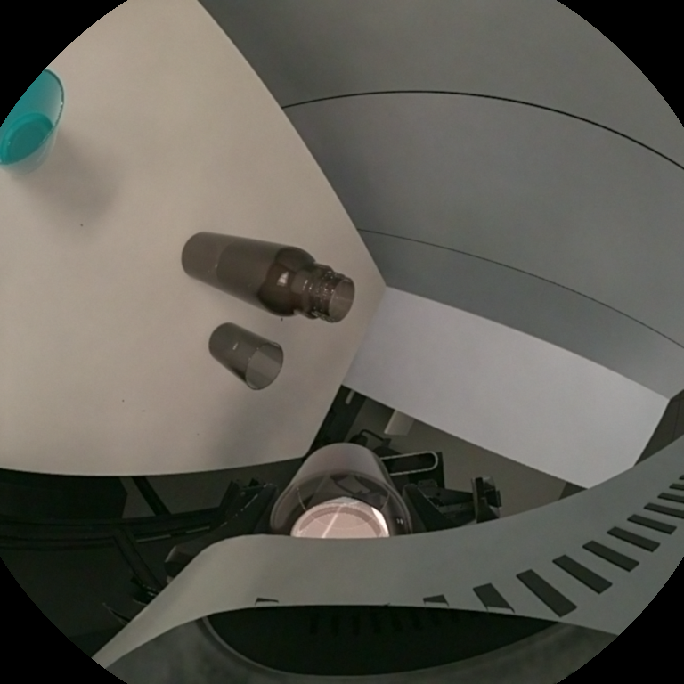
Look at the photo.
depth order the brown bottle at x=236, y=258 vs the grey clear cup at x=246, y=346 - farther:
the grey clear cup
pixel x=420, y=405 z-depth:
928 millimeters
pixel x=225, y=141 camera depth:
269 millimeters
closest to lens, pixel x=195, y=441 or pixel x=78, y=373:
pixel x=78, y=373
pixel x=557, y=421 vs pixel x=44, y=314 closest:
pixel x=44, y=314
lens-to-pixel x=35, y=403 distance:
168 millimeters
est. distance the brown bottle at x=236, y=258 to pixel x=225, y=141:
190 millimeters
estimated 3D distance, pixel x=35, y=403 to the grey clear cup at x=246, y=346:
288 millimeters
